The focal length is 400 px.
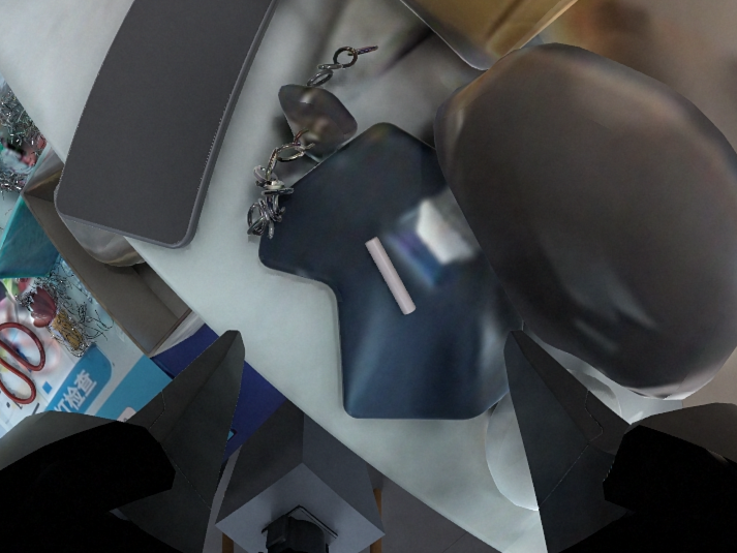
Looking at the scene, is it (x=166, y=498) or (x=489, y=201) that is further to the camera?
(x=489, y=201)

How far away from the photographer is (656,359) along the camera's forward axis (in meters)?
0.10

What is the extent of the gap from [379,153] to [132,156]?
108mm

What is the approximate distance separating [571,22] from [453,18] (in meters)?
0.07

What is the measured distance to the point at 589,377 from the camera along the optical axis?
146 mm

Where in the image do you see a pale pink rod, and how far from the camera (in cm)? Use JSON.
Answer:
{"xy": [399, 286], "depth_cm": 15.5}

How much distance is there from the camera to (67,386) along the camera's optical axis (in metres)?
0.34

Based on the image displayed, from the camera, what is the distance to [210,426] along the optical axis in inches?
3.88

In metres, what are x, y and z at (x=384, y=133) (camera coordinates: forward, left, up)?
(0.157, -0.006, 0.059)

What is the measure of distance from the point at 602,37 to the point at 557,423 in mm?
170

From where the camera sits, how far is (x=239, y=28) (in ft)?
0.49

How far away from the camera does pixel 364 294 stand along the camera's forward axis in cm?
15.9

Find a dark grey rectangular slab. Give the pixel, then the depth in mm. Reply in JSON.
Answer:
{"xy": [158, 186], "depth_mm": 149}

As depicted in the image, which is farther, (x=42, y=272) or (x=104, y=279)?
(x=42, y=272)

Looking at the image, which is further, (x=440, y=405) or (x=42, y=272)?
(x=42, y=272)

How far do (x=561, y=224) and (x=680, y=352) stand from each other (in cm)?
5.5

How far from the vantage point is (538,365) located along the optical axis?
0.334ft

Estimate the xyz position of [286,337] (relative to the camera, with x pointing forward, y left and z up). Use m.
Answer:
(0.169, 0.036, -0.026)

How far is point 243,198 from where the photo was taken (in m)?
0.16

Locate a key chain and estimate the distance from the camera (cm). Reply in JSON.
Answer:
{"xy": [307, 109], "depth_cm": 13.7}
